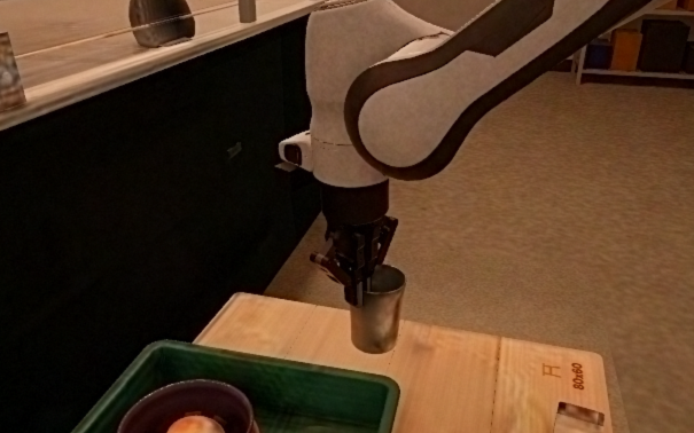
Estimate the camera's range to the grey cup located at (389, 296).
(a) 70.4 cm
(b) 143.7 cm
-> (a) 70.4 cm
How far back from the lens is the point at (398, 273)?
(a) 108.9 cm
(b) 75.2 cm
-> (b) 75.2 cm
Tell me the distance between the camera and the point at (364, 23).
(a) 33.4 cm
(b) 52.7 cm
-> (b) 52.7 cm
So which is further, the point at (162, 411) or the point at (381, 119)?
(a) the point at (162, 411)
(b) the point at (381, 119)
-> (a) the point at (162, 411)
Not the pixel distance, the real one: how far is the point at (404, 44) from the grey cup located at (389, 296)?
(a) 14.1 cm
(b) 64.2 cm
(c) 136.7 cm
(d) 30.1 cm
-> (d) 30.1 cm
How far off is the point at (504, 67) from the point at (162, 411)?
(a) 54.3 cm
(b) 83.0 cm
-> (a) 54.3 cm
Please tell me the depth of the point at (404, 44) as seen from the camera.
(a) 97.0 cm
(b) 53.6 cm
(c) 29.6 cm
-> (b) 53.6 cm
